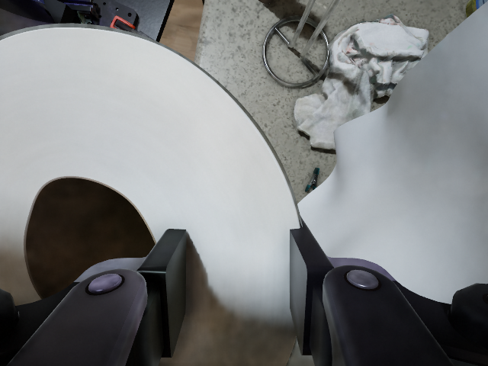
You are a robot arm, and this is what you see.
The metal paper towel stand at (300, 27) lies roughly 0.434m from the fingertips.
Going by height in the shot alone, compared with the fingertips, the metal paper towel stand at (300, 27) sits higher.
